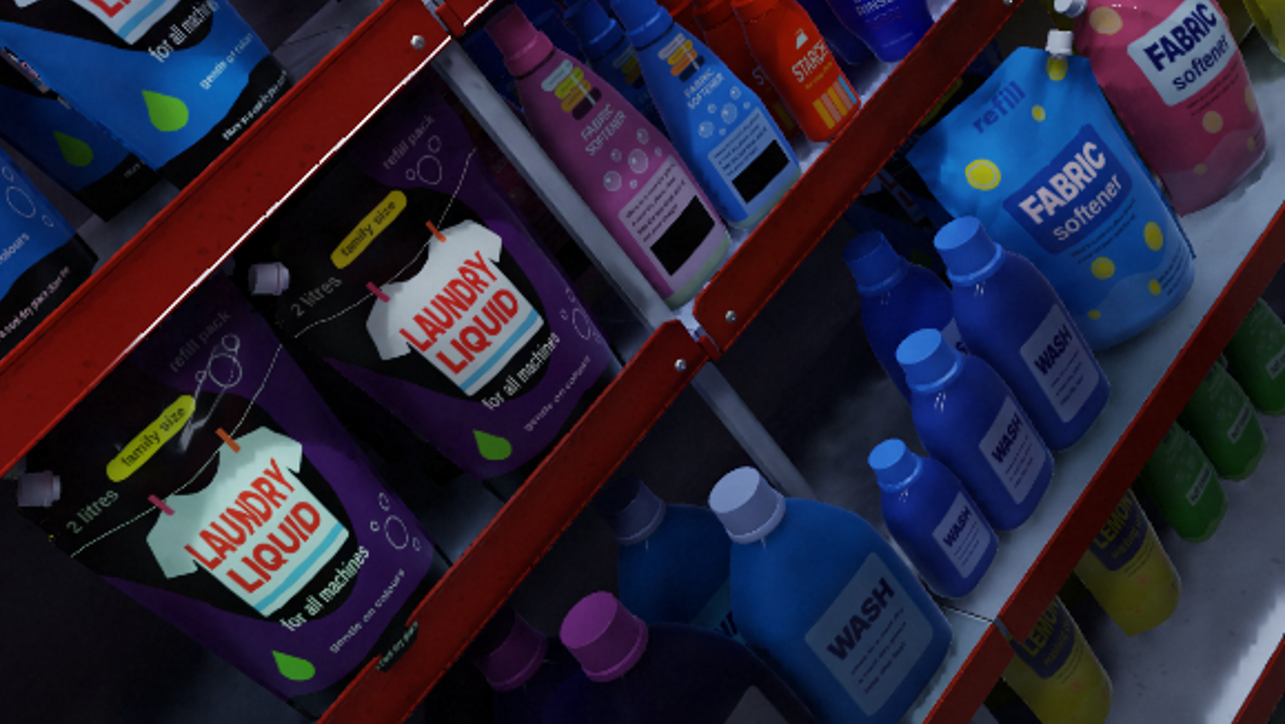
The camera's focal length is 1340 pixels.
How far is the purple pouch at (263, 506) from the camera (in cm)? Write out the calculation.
Actual size: about 17.4 cm
Edge pixels: (153, 612), (345, 430)
Size in the image = sqrt((345 - 153)^2 + (612 - 430)^2) = 265 px
Depth = focal length * actual size / size in the image = 1340 * 17.4 / 265 = 88.0 cm
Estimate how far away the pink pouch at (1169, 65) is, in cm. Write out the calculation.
Actual size: about 13.4 cm
Edge pixels: (1108, 99), (1230, 33)
Size in the image = sqrt((1230 - 1108)^2 + (99 - 33)^2) = 139 px
Depth = focal length * actual size / size in the image = 1340 * 13.4 / 139 = 129.2 cm
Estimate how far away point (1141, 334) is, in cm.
122.8
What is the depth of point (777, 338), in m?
1.484
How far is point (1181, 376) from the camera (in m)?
1.173
